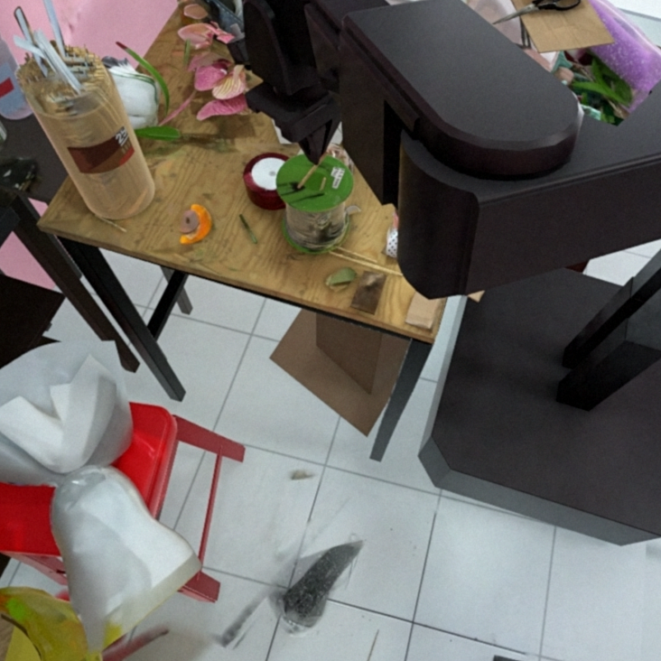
Range to the white flower seen at (145, 97)? Give it in metres. Number only.
Answer:
0.890
I'd like to know the distance between the flat brown board seen at (568, 23) and the spot at (423, 250). Give it in metres. Number only.
Answer:
0.998
what's the real distance the spot at (322, 376) to the white flower seen at (145, 97)
Give it in metres. Number only.
Answer:
0.915
how far is it the spot at (48, 375) to the spot at (339, 395)
Give it in metres. Number only.
Answer:
0.776
Give me the range from the camera to the flat brown board seen at (568, 23). Give it in metres. Number only.
Answer:
1.071
How far is it from the spot at (636, 478) over to the spot at (67, 628)? Give it in metres. Number only.
Answer:
1.172
Can you tell how far the spot at (67, 628) is from the camera? Give it in metres. Number only.
Answer:
1.068
